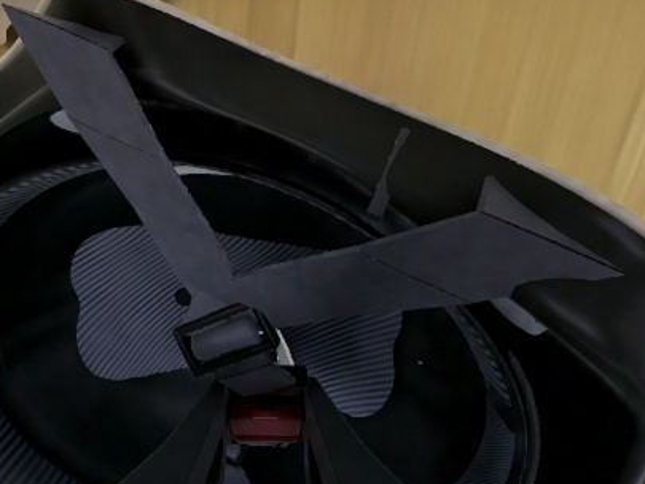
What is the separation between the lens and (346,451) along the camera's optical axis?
68mm

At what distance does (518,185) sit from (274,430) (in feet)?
0.268

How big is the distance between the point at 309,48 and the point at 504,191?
0.525ft

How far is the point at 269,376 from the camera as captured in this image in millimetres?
85

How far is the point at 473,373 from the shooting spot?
148 mm

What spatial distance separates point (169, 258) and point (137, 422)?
156 millimetres

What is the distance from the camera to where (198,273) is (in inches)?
3.02

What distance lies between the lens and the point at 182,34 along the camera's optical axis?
6.4 cm

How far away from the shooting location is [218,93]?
70mm

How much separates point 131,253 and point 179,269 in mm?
114

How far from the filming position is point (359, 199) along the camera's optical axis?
100 millimetres

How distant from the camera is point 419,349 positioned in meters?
0.172

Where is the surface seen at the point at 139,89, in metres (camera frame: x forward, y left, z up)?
(0.065, 0.036, 0.029)

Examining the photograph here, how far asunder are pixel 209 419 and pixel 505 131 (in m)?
0.214

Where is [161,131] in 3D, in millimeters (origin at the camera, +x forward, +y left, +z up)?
(101, 49, 33)

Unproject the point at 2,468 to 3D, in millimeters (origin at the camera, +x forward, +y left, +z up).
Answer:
(131, 134, -94)

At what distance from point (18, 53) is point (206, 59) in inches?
2.03

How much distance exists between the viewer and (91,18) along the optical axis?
2.24 inches
